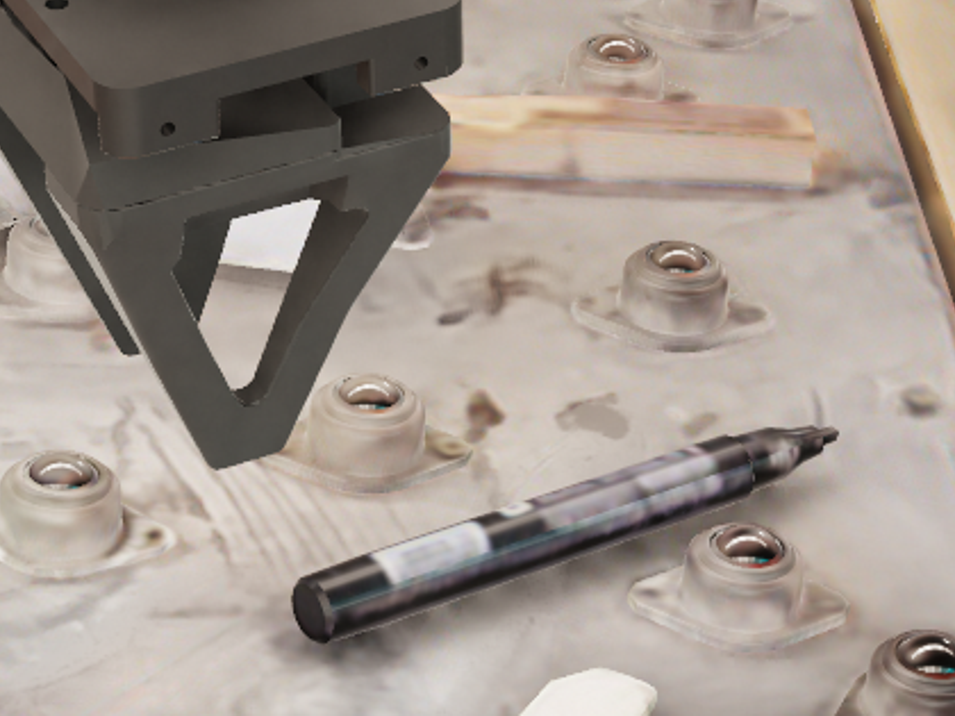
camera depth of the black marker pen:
81.6 centimeters
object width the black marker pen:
1.4 centimeters
